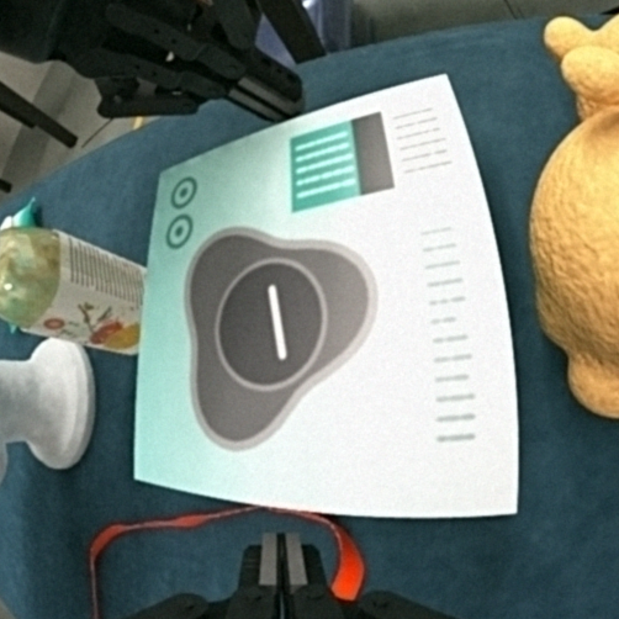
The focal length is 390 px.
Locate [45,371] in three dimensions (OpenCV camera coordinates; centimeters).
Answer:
(-25.3, 6.4, 31.4)

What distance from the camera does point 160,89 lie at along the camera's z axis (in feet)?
0.583

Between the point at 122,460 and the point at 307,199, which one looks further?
the point at 122,460

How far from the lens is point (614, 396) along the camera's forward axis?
123 mm

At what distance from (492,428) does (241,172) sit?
151 mm

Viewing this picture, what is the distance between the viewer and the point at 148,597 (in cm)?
25.1

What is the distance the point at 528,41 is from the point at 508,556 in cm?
34.5

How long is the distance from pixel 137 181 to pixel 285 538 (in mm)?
371

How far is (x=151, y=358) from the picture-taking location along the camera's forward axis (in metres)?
0.173

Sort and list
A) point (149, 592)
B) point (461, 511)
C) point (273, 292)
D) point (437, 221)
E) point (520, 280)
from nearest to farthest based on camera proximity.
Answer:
point (461, 511), point (437, 221), point (273, 292), point (520, 280), point (149, 592)

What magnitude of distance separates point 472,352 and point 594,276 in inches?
1.95

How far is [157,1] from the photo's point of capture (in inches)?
4.51

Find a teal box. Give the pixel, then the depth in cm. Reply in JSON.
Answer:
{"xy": [395, 324], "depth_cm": 12.9}

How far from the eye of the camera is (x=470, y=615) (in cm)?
16.3

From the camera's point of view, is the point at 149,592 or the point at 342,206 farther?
the point at 149,592

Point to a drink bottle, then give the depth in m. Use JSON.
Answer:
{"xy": [47, 268], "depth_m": 0.185}

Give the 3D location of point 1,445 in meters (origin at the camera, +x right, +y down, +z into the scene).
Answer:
(-0.247, 0.117, 0.236)

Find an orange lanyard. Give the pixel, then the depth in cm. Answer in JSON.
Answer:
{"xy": [343, 585], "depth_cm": 19.3}

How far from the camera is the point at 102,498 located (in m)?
0.294

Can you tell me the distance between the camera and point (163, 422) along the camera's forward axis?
0.162 meters
